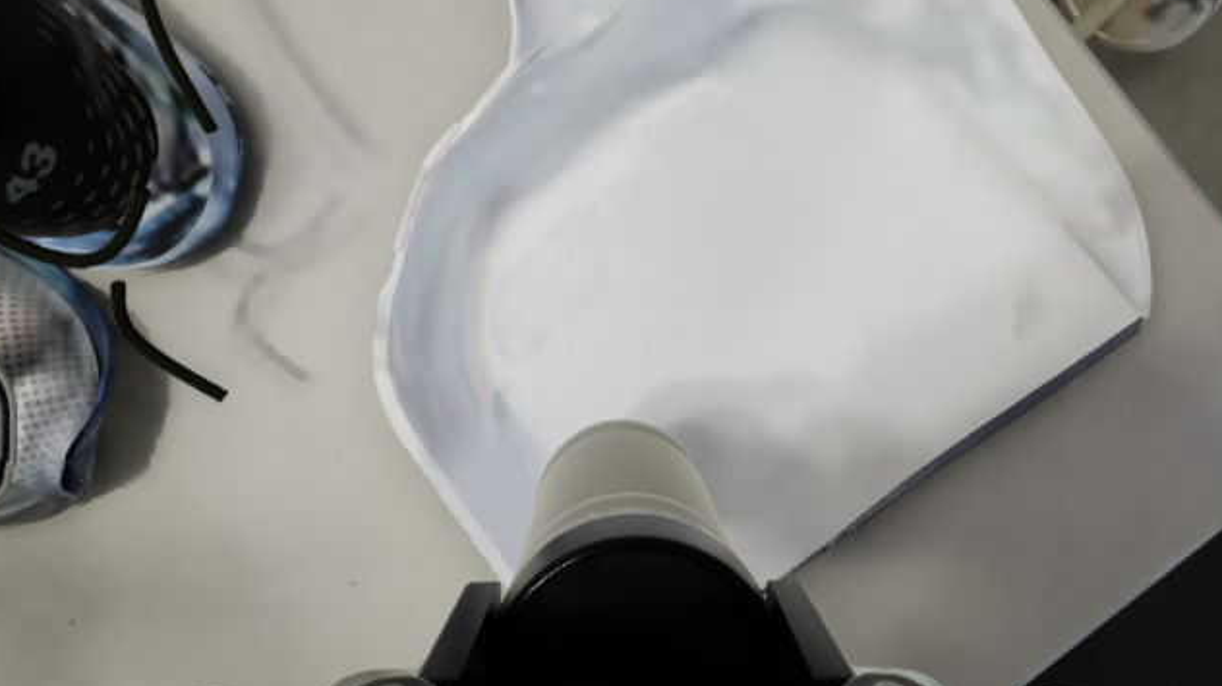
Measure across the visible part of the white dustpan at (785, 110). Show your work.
True span ≈ 20.6 cm
Opposite edges: (435, 144), (1067, 83)
Span in pixels = √((1067 − 435)² + (144 − 83)²) = 635 px
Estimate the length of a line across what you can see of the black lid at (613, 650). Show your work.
True span ≈ 4.7 cm
Opposite edges: (487, 650), (781, 650)
Span in pixels = 781 − 487 = 294 px
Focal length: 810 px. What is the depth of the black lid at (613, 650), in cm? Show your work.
Distance from the camera = focal length × true span ÷ span in pixels = 810 × 4.7 ÷ 294 = 12.9 cm
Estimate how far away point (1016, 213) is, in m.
0.30
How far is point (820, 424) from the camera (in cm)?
29.3
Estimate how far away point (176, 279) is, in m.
0.30
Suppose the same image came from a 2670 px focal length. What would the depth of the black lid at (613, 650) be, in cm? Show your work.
Distance from the camera = focal length × true span ÷ span in pixels = 2670 × 4.7 ÷ 294 = 42.7 cm
